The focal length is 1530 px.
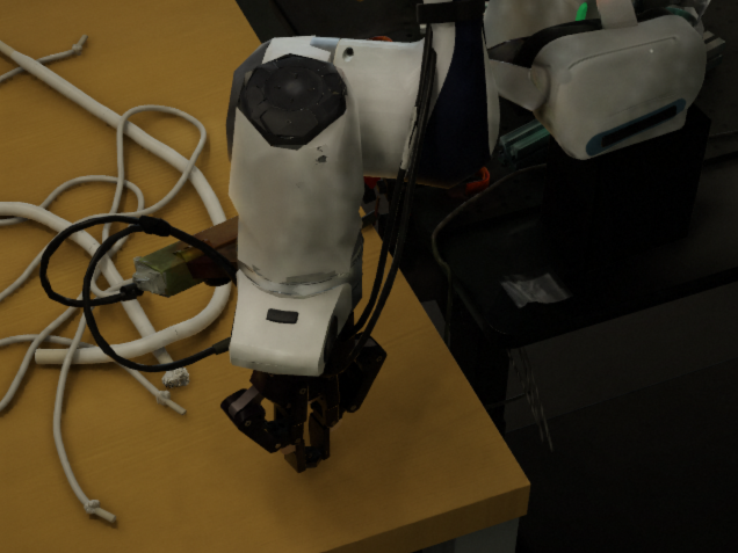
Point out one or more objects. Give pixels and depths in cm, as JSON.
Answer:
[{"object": "thin white rope", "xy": [176, 189], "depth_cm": 145.8}, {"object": "headset", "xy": [613, 104], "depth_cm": 125.1}, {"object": "curved thick white rope", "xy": [179, 333], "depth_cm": 130.5}]

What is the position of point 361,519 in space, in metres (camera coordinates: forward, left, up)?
(1.197, 0.006, -0.190)

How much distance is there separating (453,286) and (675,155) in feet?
0.760

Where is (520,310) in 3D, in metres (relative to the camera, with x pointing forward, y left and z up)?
(1.352, -0.134, -0.030)

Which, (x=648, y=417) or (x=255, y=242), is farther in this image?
(x=648, y=417)

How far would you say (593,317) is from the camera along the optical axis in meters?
1.357

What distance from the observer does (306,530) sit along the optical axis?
118.9cm

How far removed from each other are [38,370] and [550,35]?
51.6 centimetres

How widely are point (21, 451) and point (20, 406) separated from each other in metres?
0.049

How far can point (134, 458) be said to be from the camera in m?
1.239

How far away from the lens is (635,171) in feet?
4.334

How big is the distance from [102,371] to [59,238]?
0.288 m

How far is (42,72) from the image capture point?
5.199ft

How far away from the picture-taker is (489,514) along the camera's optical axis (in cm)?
123.0

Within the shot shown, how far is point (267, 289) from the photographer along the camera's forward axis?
3.388ft

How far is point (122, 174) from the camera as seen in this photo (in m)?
1.475

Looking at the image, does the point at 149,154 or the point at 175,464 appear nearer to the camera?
the point at 175,464

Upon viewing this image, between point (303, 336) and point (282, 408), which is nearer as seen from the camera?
point (303, 336)
